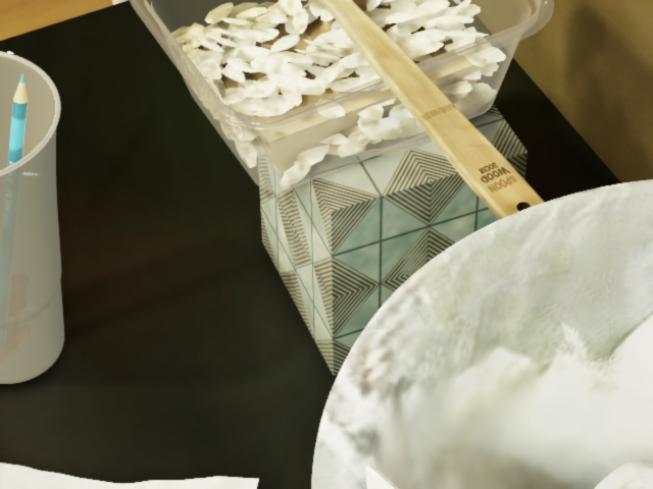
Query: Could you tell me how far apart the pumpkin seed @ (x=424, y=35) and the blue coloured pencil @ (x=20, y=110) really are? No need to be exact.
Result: 0.21m
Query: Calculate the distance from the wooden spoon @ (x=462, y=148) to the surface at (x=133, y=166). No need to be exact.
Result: 0.35m
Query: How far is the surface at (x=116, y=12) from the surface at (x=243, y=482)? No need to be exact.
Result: 0.43m
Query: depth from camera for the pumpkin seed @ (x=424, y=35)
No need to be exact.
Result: 0.90m
